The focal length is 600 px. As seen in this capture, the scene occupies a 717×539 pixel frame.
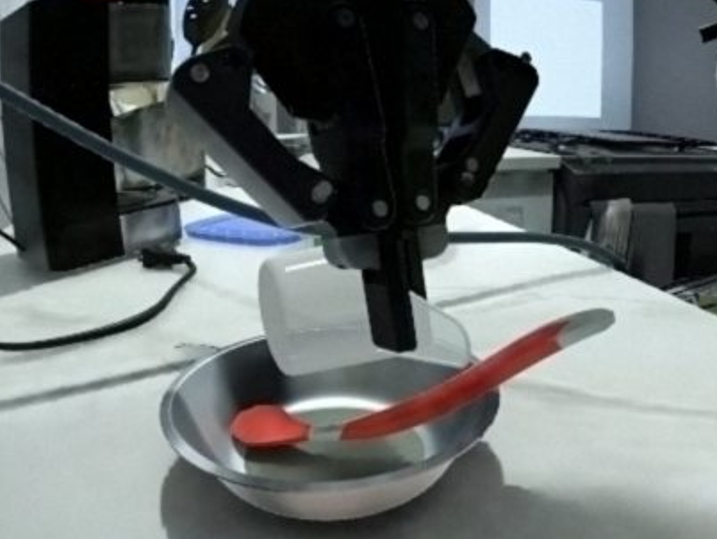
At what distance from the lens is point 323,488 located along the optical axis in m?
0.16

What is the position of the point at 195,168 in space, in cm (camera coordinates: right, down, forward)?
(-25.0, -15.1, 87.8)

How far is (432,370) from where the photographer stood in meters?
0.26

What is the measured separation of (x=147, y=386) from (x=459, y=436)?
0.17 m

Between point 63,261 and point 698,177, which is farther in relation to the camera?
point 698,177

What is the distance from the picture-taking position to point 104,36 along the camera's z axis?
489 mm

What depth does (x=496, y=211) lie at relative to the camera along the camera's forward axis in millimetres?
1422

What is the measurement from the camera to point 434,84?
6.89 inches

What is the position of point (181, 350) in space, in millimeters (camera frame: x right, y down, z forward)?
(-106, 48, 342)

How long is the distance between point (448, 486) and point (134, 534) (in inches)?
4.56

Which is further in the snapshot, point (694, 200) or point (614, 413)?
point (694, 200)

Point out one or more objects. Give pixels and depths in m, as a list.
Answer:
- black slotted utensil (195, 25): 0.872 m
- red-white spoon (486, 375): 0.203 m
- dark blue-grey cable (113, 150): 0.306 m

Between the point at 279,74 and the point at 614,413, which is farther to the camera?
the point at 614,413

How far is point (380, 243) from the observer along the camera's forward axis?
17.7cm

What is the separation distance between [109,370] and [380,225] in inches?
8.61

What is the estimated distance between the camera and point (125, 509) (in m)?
0.20

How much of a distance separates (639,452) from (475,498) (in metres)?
0.07

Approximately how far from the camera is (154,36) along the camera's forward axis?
53.0 centimetres
